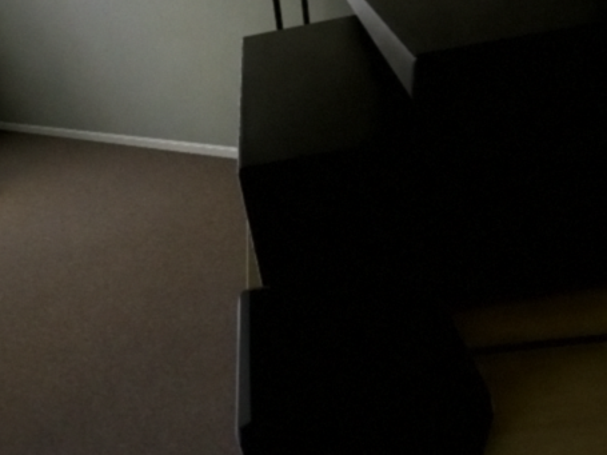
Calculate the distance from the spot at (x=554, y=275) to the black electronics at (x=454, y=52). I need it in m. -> Around 0.145 metres.
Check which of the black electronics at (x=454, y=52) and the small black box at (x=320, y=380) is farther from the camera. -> The black electronics, by depth.
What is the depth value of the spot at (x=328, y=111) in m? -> The spot at (x=328, y=111) sits about 0.309 metres away.
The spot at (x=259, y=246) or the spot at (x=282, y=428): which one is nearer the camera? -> The spot at (x=282, y=428) is nearer.
